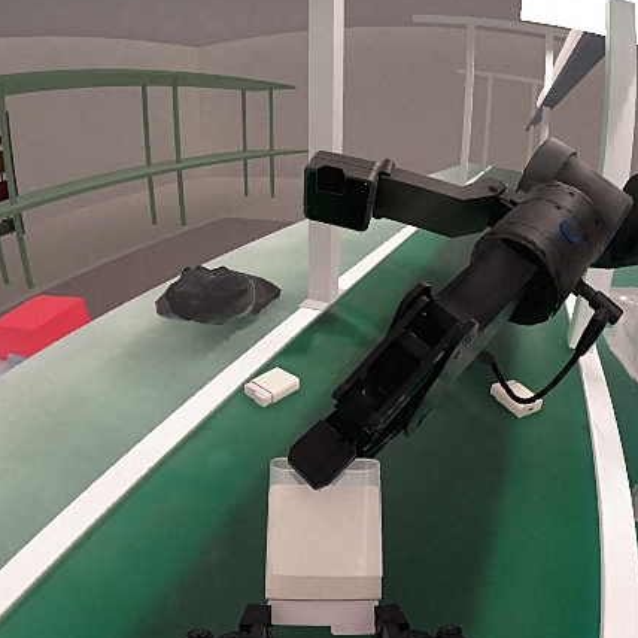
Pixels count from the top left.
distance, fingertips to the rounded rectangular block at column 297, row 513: 1.6 in
